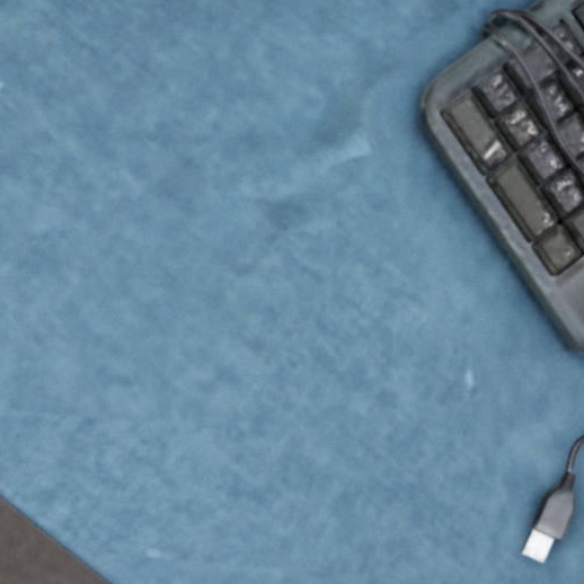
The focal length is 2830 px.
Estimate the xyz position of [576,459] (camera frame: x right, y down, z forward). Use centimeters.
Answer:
(13.6, 8.0, 135.8)

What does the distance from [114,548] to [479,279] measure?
8.50 inches

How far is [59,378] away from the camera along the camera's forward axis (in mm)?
1289

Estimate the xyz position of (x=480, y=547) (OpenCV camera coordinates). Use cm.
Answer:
(8.9, 12.0, 134.5)

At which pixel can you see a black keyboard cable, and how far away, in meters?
(541, 541), 1.350 meters

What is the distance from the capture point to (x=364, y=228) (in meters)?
1.330

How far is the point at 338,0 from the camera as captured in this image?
132.7cm

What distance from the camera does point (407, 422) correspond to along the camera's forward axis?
4.380 ft

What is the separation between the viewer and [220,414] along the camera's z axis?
1310 mm

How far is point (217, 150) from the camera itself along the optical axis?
1.310 meters

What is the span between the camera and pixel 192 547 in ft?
4.285

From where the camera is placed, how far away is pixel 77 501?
129.1 cm
